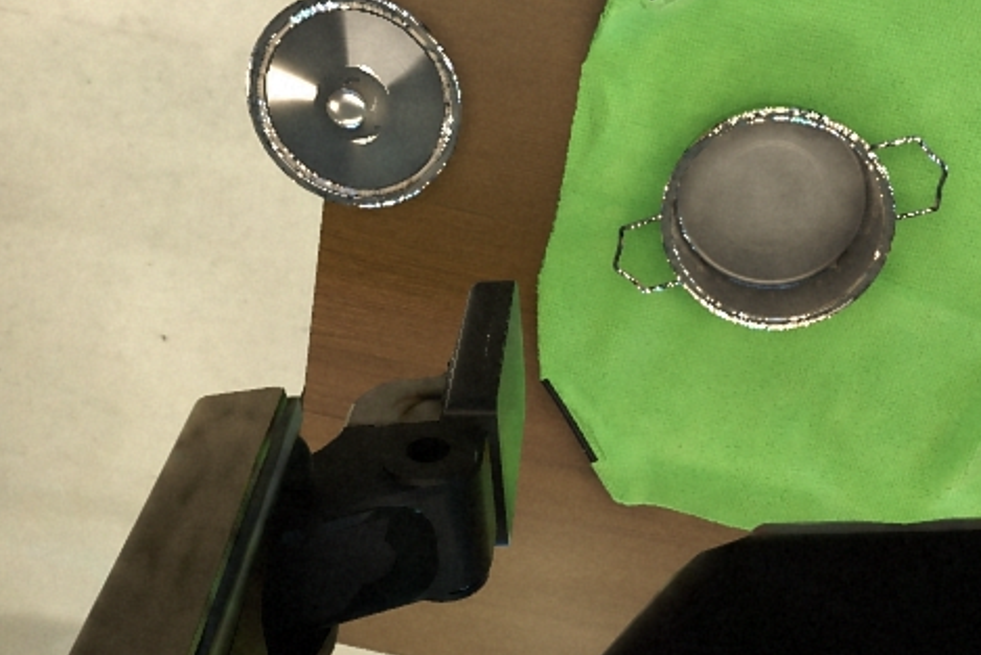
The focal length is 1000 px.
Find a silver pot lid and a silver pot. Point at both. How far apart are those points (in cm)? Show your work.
Silver pot lid: at (373, 97), depth ≈ 44.5 cm
Silver pot: at (733, 206), depth ≈ 45.3 cm
Offset in the image plane ≈ 16.7 cm
Depth offset = 45.3 − 44.5 = 0.8 cm
Total distance = √(offset in the image plane² + depth offset²) = √(16.7² + 0.8²) = 16.7 cm
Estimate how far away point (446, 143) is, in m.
0.451
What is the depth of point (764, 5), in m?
0.421
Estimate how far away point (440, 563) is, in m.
0.115
